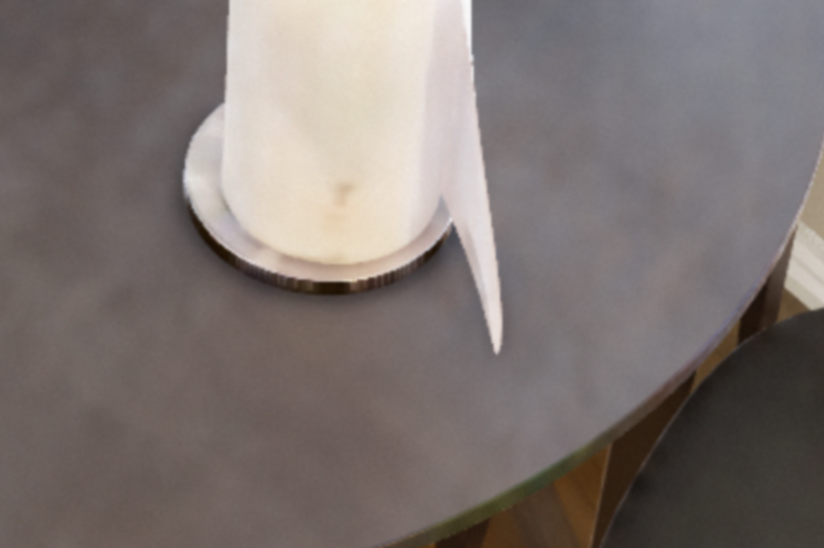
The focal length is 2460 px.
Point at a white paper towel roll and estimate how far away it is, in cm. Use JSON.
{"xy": [311, 126], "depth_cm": 136.5}
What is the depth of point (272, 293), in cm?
145.2
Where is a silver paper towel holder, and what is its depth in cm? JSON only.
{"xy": [212, 229], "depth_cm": 145.7}
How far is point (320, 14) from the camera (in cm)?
130.0
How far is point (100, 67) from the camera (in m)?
1.552
